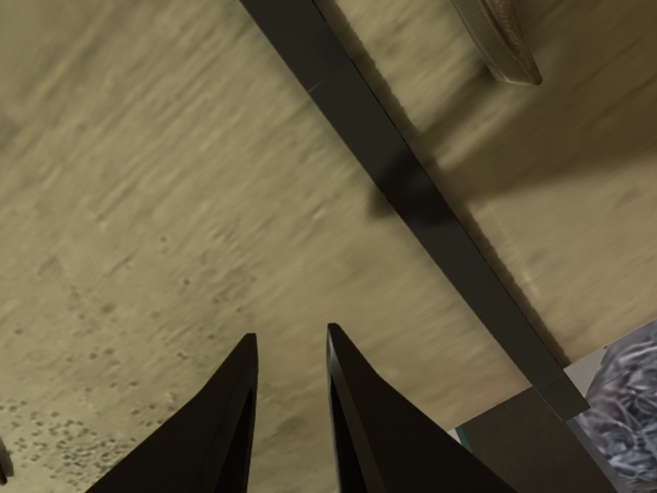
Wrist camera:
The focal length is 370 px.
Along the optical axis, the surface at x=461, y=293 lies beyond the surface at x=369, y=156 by 0.030m.
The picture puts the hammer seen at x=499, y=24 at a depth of 0.094m.
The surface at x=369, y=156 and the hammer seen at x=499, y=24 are 0.051m apart.
